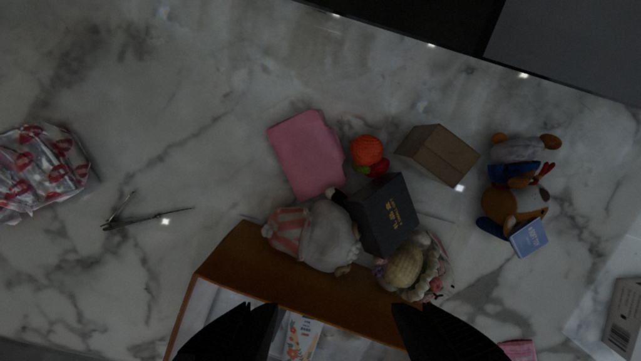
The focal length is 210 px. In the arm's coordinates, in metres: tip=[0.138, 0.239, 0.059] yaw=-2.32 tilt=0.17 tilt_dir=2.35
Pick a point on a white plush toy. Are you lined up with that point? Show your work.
White plush toy: at (313, 240)
Spot straight below the gripper: (330, 253)
Offset right in the image: about -0.019 m
Offset up in the image: about 0.011 m
Image right, in the arm's axes = (cos(yaw), sin(yaw)) = (cos(-2.32), sin(-2.32)) = (-0.681, -0.732)
Image up, in the arm's axes = (-sin(yaw), cos(yaw)) = (0.732, -0.681)
Move = offset right * image right + offset up * image up = -0.019 * (-0.681, -0.732) + 0.011 * (0.732, -0.681) = (0.021, 0.006) m
Goal = tip + move = (0.138, 0.239) + (0.021, 0.006) = (0.159, 0.245) m
Length of the move = sqrt(0.021^2 + 0.006^2) = 0.022 m
Lined up (within 0.02 m)? 0.022 >= 0.02, so no
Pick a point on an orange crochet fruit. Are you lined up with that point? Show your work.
Orange crochet fruit: at (376, 167)
Spot straight below the gripper: (330, 253)
Offset right in the image: about 0.053 m
Offset up in the image: about 0.089 m
Image right, in the arm's axes = (cos(yaw), sin(yaw)) = (cos(-2.32), sin(-2.32)) = (-0.681, -0.732)
Image up, in the arm's axes = (-sin(yaw), cos(yaw)) = (0.732, -0.681)
Move = offset right * image right + offset up * image up = 0.053 * (-0.681, -0.732) + 0.089 * (0.732, -0.681) = (0.029, -0.099) m
Goal = tip + move = (0.138, 0.239) + (0.029, -0.099) = (0.167, 0.140) m
Length of the move = sqrt(0.029^2 + (-0.099)^2) = 0.103 m
Lined up (within 0.02 m)? 0.103 >= 0.02, so no
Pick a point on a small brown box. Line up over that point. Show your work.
Small brown box: at (439, 167)
Spot straight below the gripper: (330, 253)
Offset right in the image: about 0.110 m
Offset up in the image: about 0.096 m
Image right, in the arm's axes = (cos(yaw), sin(yaw)) = (cos(-2.32), sin(-2.32)) = (-0.681, -0.732)
Image up, in the arm's axes = (-sin(yaw), cos(yaw)) = (0.732, -0.681)
Move = offset right * image right + offset up * image up = 0.110 * (-0.681, -0.732) + 0.096 * (0.732, -0.681) = (-0.005, -0.146) m
Goal = tip + move = (0.138, 0.239) + (-0.005, -0.146) = (0.133, 0.093) m
Length of the move = sqrt((-0.005)^2 + (-0.146)^2) = 0.146 m
Already lined up (within 0.02 m)? 0.146 >= 0.02, so no
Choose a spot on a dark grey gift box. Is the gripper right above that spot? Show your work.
Dark grey gift box: at (386, 207)
Spot straight below the gripper: (330, 253)
Offset right in the image: about 0.062 m
Offset up in the image: about 0.049 m
Image right, in the arm's axes = (cos(yaw), sin(yaw)) = (cos(-2.32), sin(-2.32)) = (-0.681, -0.732)
Image up, in the arm's axes = (-sin(yaw), cos(yaw)) = (0.732, -0.681)
Move = offset right * image right + offset up * image up = 0.062 * (-0.681, -0.732) + 0.049 * (0.732, -0.681) = (-0.006, -0.079) m
Goal = tip + move = (0.138, 0.239) + (-0.006, -0.079) = (0.132, 0.160) m
Length of the move = sqrt((-0.006)^2 + (-0.079)^2) = 0.079 m
Lined up (within 0.02 m)? 0.079 >= 0.02, so no
